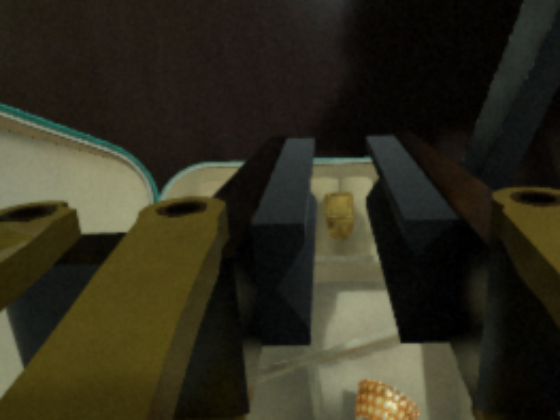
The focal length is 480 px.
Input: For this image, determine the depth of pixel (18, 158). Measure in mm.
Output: 141 millimeters
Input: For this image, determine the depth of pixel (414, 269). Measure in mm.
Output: 77 millimeters
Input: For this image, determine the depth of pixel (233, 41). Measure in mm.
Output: 216 millimeters
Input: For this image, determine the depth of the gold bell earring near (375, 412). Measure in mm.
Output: 127 millimeters
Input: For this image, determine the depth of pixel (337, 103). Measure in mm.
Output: 198 millimeters
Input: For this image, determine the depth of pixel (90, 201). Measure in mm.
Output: 146 millimeters
